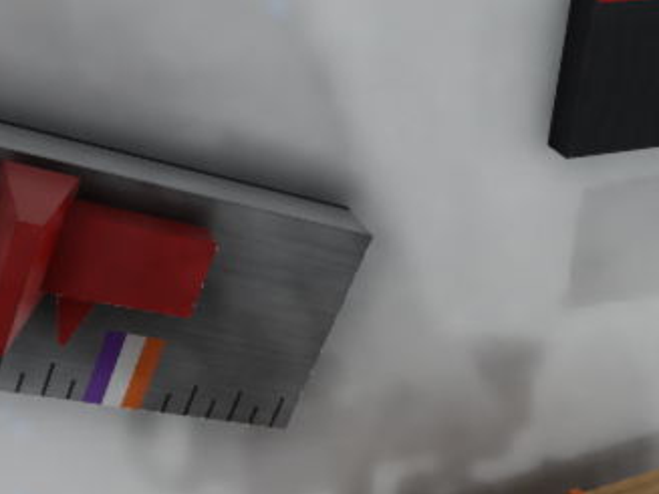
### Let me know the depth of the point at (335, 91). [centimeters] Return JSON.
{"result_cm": 20.8}

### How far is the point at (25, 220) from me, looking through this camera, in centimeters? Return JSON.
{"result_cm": 15.6}

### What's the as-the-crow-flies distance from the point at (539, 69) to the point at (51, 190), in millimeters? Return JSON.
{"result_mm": 107}

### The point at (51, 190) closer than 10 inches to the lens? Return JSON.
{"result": true}

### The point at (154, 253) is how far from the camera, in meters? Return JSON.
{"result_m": 0.185}

